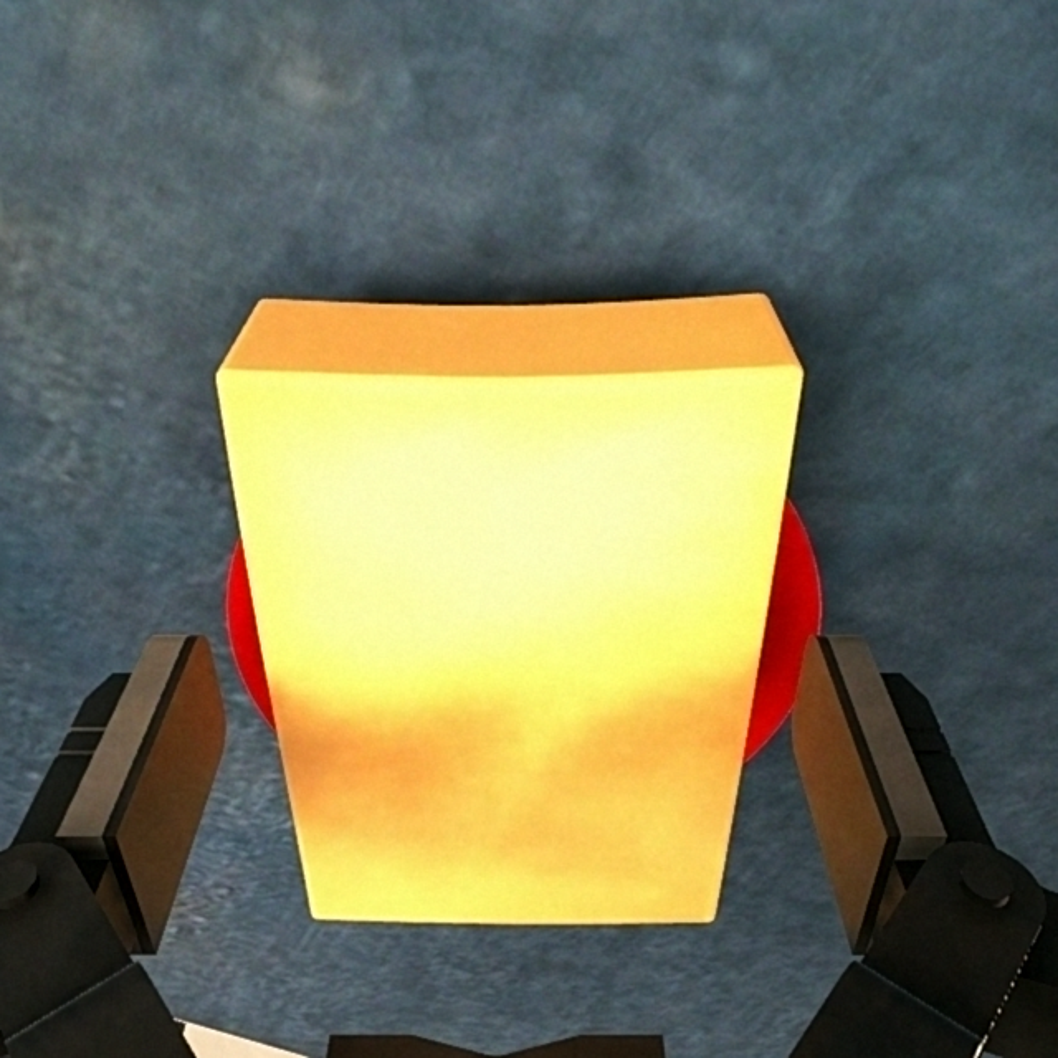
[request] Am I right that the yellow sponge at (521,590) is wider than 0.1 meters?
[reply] No
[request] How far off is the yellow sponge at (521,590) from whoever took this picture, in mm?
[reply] About 134 millimeters.
